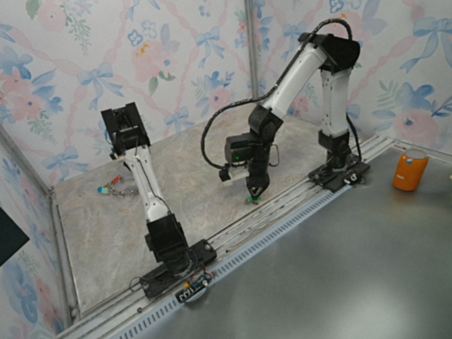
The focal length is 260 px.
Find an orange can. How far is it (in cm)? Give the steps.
Position in the image: (415, 167)
Endpoints: (402, 189), (418, 148)
Size in the image = √((418 − 402)² + (189 − 148)²) = 44 px
Actual size ≈ 12.4 cm
Depth = focal length × actual size ÷ size in the image = 260 × 12.4 ÷ 44 = 73.3 cm
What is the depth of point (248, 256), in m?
0.68
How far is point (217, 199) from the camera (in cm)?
88.4
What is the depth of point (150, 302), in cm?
62.9
